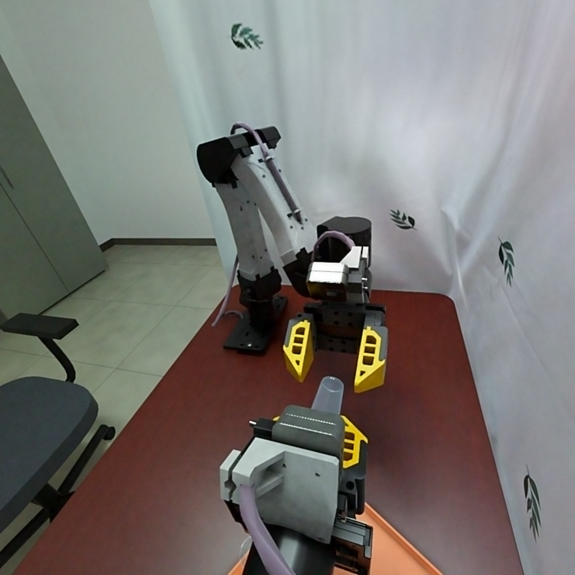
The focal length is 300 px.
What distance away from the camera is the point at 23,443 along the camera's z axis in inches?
33.58

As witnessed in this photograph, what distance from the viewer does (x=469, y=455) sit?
17.18 inches

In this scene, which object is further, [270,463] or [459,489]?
[459,489]

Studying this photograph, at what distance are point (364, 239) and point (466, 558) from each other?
387mm

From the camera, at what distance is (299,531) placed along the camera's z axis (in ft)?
0.630

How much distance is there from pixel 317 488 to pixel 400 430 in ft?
1.204

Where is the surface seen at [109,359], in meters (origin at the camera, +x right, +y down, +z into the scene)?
(-1.074, 0.433, 1.828)

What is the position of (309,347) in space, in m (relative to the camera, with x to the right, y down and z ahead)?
(0.025, 0.069, 0.349)

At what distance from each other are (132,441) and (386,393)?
45.2 centimetres

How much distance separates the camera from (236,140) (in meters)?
0.434

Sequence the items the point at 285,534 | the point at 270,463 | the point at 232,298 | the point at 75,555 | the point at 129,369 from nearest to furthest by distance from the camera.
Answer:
the point at 270,463 → the point at 285,534 → the point at 75,555 → the point at 232,298 → the point at 129,369

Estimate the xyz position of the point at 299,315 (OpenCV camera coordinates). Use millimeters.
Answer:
(15, 34, 365)

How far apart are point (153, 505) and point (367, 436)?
1.087 feet

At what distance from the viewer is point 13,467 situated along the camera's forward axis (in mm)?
795

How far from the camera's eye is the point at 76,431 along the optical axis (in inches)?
34.66

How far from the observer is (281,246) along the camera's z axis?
48.2cm

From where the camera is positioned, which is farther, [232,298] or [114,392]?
[114,392]

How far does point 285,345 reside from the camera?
339 mm

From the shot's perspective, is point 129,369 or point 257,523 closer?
point 257,523

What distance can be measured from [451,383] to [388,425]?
148 millimetres

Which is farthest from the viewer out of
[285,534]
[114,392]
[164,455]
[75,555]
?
[114,392]

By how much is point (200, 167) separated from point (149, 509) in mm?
535

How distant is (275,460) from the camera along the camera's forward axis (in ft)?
0.558
